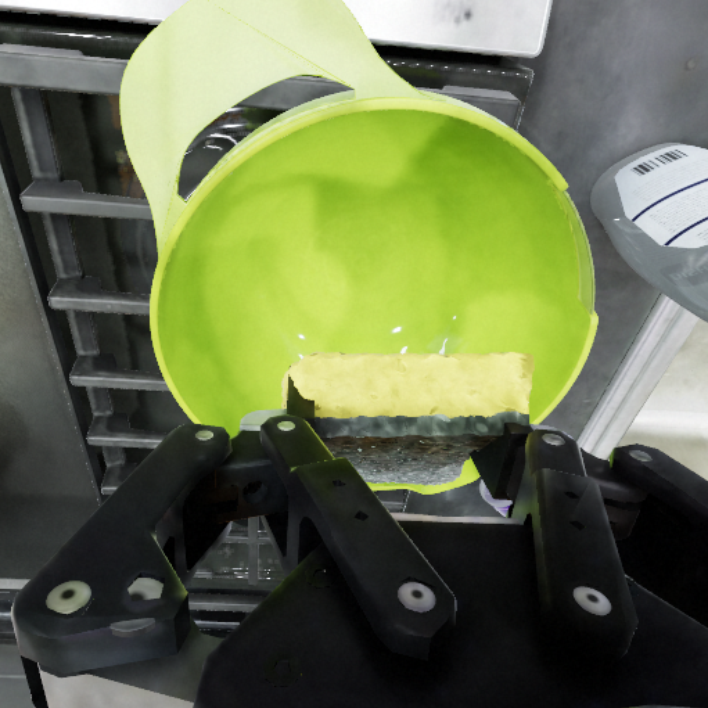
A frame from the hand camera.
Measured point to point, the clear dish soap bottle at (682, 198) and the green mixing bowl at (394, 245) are 7 inches apart.
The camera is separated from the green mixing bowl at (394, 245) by 11 inches.
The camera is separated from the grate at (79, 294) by 12 inches.
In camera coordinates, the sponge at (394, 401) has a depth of 6 inches.
